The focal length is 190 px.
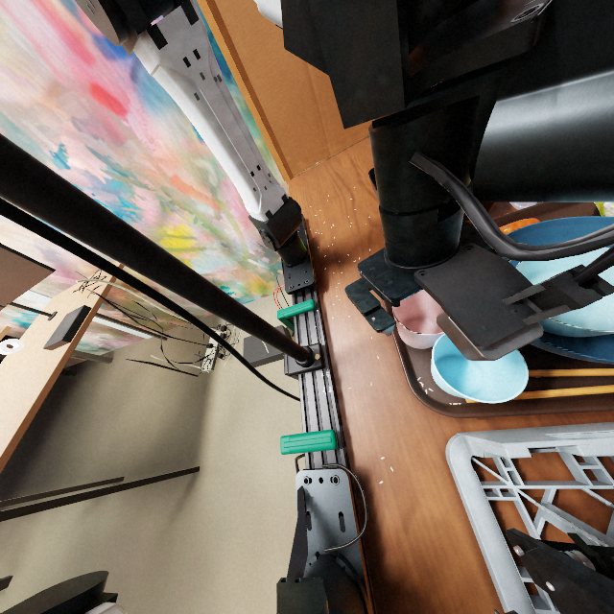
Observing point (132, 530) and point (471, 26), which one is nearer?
point (471, 26)

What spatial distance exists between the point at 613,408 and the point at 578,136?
0.977 feet

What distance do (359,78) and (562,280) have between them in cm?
14.6

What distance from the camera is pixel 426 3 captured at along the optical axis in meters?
0.060

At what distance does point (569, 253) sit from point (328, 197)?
0.631 metres

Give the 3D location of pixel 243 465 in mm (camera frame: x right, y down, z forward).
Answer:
(-349, 868, 1029)

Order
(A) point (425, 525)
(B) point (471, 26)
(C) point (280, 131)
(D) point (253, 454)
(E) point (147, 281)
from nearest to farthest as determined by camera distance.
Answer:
1. (B) point (471, 26)
2. (A) point (425, 525)
3. (C) point (280, 131)
4. (D) point (253, 454)
5. (E) point (147, 281)

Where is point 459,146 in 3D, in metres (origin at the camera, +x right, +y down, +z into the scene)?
(0.080, -0.084, 0.099)

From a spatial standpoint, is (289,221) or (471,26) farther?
(289,221)

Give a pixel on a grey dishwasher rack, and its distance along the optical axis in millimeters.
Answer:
[476,502], 196 millimeters

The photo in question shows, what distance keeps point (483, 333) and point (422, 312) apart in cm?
19.2

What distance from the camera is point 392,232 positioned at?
14.7 centimetres

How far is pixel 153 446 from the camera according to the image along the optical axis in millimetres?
1317

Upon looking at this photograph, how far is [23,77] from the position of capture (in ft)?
1.902

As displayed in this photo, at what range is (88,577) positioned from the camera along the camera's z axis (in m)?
0.205

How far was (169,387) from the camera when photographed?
153.5 cm

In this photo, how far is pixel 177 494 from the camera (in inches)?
42.93

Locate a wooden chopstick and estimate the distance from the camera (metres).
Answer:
(552, 394), 0.215 metres

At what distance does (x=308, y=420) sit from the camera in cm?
30.0
